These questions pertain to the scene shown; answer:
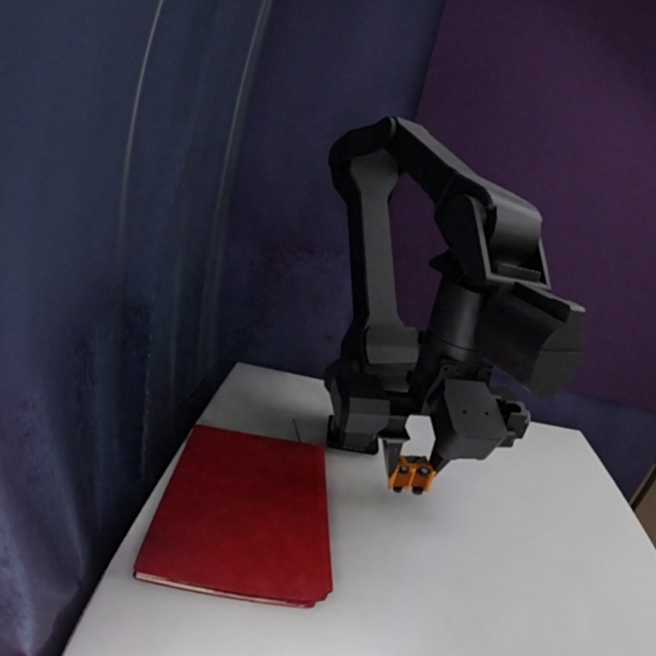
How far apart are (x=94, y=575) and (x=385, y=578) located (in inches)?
10.94

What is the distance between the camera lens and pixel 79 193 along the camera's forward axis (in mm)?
237

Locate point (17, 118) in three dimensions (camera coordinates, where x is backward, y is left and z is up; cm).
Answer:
(-16.5, 16.9, 11.7)

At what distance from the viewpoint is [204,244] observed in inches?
20.13

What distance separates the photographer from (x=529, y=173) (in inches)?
20.91

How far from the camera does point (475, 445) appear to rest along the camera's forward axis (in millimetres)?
283

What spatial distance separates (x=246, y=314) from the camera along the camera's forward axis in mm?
656

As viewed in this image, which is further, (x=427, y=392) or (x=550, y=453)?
(x=550, y=453)

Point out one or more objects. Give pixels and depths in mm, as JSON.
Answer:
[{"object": "red notebook", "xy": [212, 535], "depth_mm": 316}]

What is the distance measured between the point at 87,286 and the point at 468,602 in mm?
407

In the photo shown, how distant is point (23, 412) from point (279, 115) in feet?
1.662

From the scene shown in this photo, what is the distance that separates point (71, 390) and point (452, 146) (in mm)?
538

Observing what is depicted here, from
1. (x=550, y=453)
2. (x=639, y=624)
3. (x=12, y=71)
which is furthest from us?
(x=550, y=453)

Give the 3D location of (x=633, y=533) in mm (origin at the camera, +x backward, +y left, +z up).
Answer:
(-388, -392, -258)

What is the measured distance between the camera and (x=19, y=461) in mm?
205

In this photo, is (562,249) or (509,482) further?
(562,249)

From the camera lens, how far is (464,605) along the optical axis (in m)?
0.291

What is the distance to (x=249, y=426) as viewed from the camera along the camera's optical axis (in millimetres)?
497
